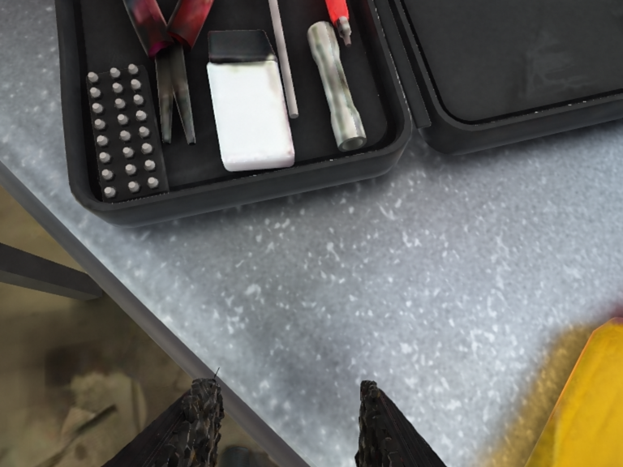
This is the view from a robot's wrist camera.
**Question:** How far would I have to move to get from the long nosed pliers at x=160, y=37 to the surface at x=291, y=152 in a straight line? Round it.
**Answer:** 9 cm

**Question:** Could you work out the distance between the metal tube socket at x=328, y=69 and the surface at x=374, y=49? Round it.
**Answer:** 4 cm

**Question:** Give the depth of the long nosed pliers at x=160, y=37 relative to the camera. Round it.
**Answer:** 22 cm

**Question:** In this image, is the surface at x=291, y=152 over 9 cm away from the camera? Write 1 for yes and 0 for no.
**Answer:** 1

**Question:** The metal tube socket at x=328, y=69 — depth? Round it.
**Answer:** 22 cm

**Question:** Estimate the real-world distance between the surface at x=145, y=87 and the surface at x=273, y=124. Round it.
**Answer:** 7 cm

